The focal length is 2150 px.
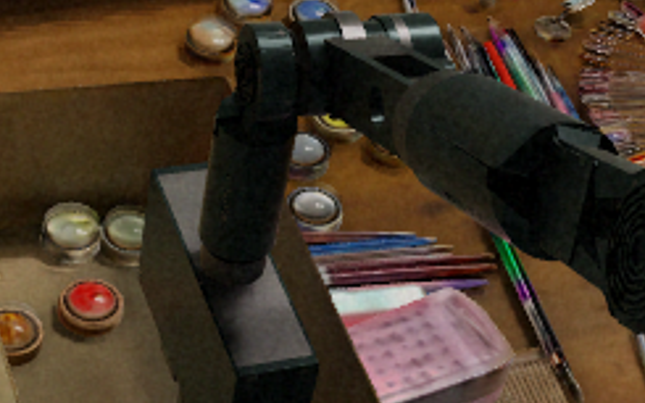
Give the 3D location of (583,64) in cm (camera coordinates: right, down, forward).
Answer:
(18.9, -9.9, 156.7)

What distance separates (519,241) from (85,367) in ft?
1.743

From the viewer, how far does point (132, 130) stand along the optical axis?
132.5 cm

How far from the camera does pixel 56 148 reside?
1.316 m

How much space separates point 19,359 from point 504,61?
1.510 feet

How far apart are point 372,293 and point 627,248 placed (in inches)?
23.55

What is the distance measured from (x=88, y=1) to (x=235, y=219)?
20.23 inches

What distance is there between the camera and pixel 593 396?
1329mm

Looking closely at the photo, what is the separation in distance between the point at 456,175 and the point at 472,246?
1.927 ft

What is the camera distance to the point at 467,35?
1556 millimetres

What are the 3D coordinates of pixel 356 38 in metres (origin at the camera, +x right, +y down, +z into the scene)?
(0.016, -0.076, 1.005)

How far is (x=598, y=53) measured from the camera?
1579 mm

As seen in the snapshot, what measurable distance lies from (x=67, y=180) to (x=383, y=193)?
22.1 cm

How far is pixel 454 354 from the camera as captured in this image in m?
1.236

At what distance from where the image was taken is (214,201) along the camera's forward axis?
41.61 inches

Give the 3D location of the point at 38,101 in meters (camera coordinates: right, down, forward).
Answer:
(-0.170, -0.060, 1.284)

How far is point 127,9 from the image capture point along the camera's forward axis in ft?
5.027

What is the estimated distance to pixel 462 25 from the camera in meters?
1.579
